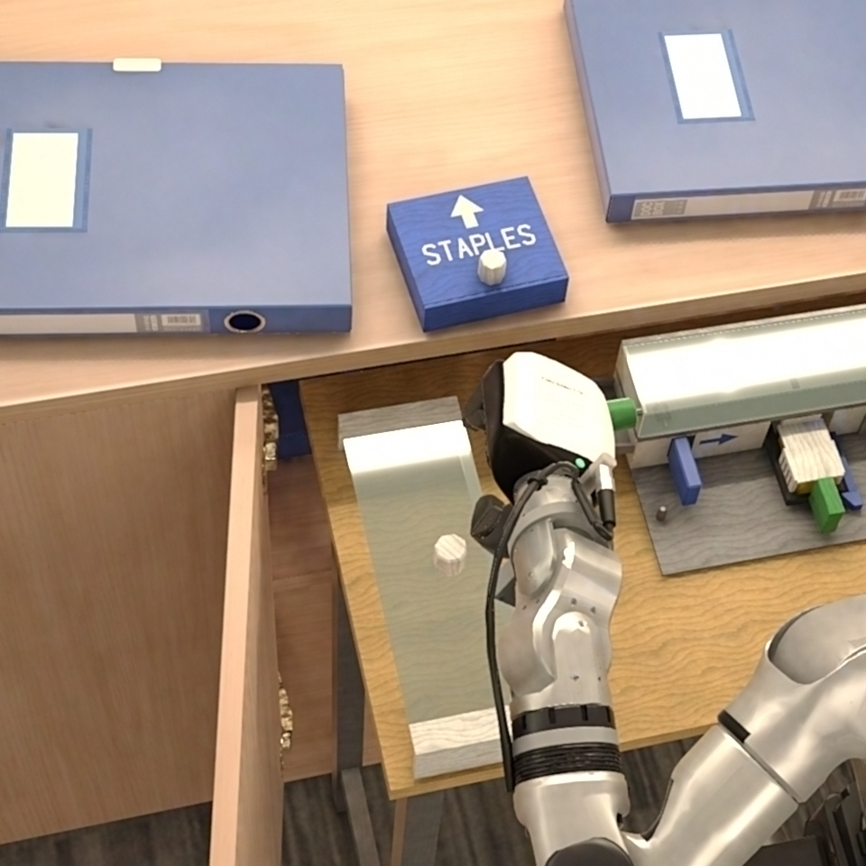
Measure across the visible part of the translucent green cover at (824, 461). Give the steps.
True size ≈ 18.3 cm
Endpoints: (798, 314), (839, 544)
Size in pixels = √((839 − 798)² + (544 − 314)²) = 234 px
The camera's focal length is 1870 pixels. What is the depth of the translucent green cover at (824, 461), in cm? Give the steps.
Distance = focal length × true size / size in pixels = 1870 × 18.3 / 234 = 146.2 cm
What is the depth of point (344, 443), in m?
1.447
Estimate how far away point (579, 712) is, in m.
1.061
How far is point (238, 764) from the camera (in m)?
1.223
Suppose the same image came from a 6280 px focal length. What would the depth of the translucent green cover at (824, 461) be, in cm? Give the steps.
Distance = focal length × true size / size in pixels = 6280 × 18.3 / 234 = 491.1 cm
